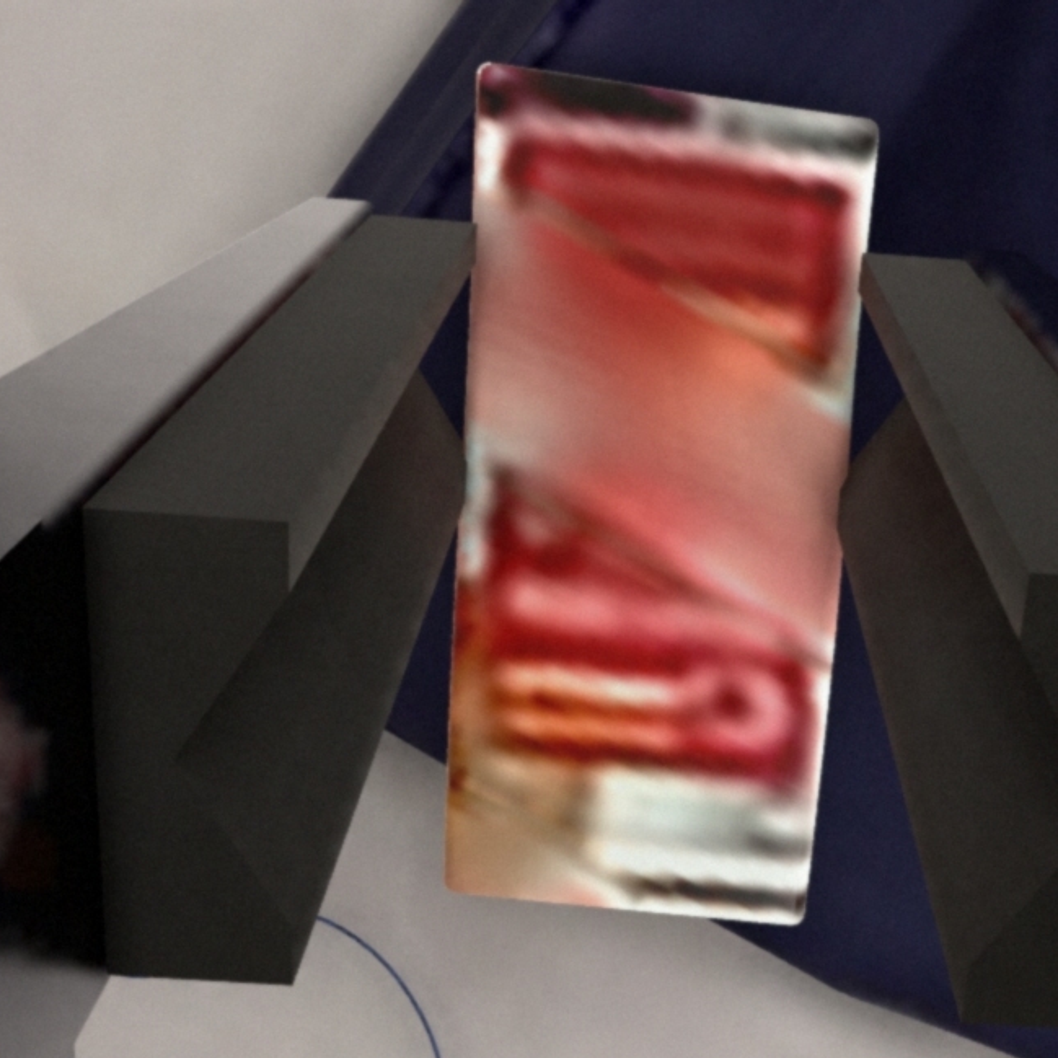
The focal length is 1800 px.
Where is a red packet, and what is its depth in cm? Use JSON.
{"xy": [615, 643], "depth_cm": 13.4}
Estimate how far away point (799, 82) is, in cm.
16.6
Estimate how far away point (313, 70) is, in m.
0.206
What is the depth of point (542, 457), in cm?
13.3
